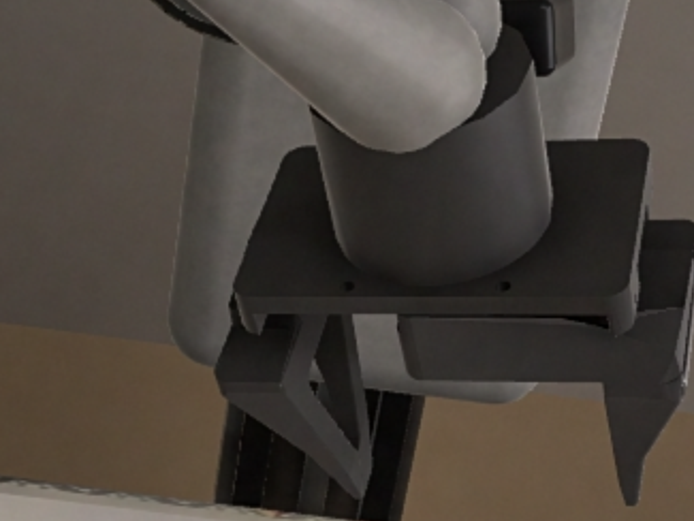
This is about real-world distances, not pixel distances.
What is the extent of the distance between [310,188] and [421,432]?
70.28 inches

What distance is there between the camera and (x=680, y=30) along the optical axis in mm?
2178

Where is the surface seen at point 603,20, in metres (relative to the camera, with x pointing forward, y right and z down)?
(0.739, 0.102, -0.096)

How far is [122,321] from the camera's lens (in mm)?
2352

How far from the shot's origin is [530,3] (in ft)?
1.72

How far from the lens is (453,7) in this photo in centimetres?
44.2

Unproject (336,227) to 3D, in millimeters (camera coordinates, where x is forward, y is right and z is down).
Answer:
(477, -3, -9)

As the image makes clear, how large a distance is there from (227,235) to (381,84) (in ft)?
1.20

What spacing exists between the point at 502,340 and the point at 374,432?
503mm

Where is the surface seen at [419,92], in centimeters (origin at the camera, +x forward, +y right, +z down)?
(42.4, 1.7, -3.8)

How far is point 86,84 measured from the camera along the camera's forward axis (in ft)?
7.24

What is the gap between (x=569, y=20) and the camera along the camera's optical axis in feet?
1.80

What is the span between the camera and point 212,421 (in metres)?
2.22

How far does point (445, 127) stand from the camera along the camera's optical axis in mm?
432

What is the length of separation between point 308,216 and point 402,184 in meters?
0.06

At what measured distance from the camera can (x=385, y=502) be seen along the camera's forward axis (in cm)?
97.7
